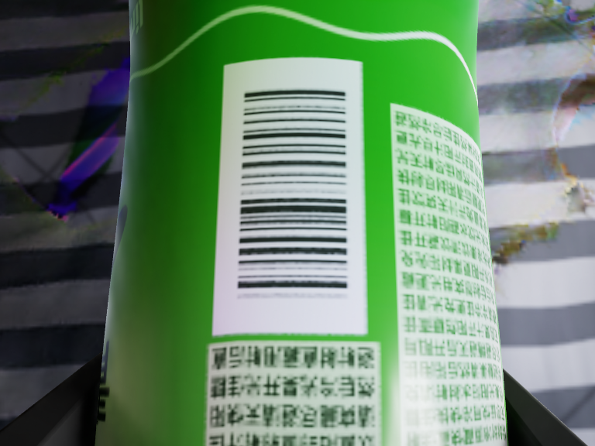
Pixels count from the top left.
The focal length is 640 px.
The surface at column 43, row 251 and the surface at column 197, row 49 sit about 9.7cm from each other.
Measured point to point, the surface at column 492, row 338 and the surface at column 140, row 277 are 4.8cm apart.
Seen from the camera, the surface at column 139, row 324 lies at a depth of 8.2cm.
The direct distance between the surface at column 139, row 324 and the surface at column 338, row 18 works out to 4.8cm.
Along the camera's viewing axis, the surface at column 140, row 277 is 8.4cm out.
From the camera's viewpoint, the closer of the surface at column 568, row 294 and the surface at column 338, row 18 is the surface at column 338, row 18.
